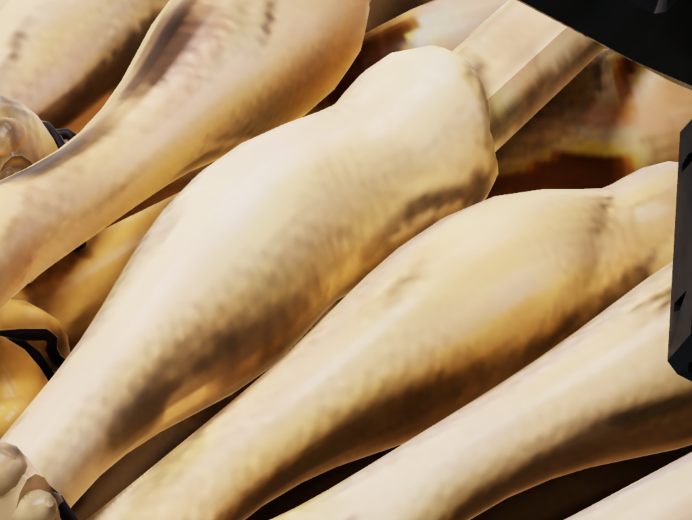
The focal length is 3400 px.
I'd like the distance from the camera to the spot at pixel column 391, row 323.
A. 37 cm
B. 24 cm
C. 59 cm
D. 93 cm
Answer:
C
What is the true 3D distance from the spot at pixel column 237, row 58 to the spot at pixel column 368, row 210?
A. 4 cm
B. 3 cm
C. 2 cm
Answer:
A
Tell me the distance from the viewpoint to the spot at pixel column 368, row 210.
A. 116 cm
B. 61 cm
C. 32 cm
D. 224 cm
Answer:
B
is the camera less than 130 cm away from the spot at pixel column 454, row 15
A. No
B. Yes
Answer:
B
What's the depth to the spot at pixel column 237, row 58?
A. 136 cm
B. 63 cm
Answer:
B
